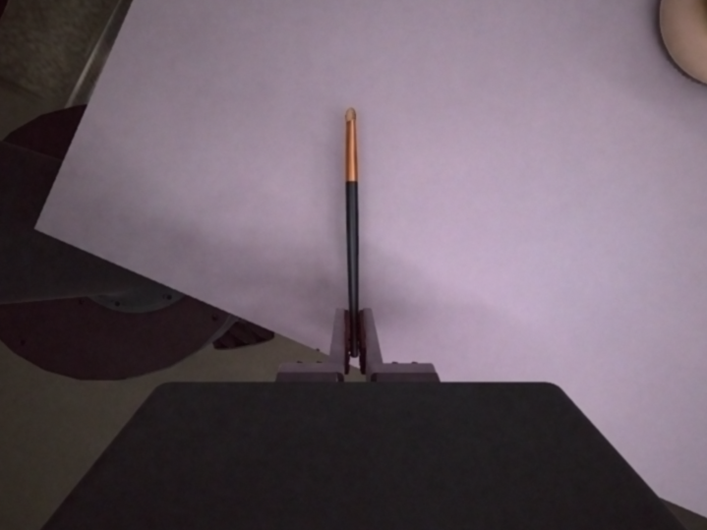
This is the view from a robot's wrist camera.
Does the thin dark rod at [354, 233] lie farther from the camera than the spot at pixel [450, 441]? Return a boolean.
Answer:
True
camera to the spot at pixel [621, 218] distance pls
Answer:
251mm
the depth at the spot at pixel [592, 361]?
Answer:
251mm
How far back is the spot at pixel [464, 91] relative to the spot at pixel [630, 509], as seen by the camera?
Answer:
160mm
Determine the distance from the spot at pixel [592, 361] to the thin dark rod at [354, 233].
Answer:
193mm
